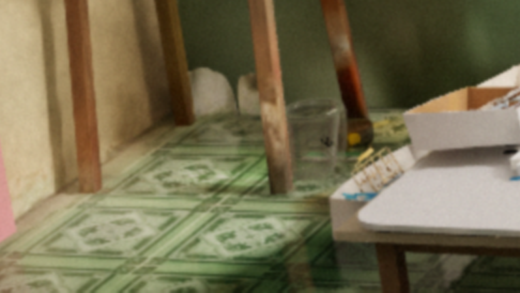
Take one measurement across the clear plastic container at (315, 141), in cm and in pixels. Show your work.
True size ≈ 18.3 cm
Endpoints: (315, 97), (315, 179)
Size in pixels = 179 - 97 = 82 px
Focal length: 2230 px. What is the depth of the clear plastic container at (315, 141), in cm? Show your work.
Distance = focal length * true size / size in pixels = 2230 * 18.3 / 82 = 497.7 cm
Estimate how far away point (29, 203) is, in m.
4.82
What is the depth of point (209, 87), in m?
5.23
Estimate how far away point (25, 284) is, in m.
4.39
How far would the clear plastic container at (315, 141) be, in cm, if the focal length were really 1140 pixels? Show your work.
Distance = focal length * true size / size in pixels = 1140 * 18.3 / 82 = 254.4 cm
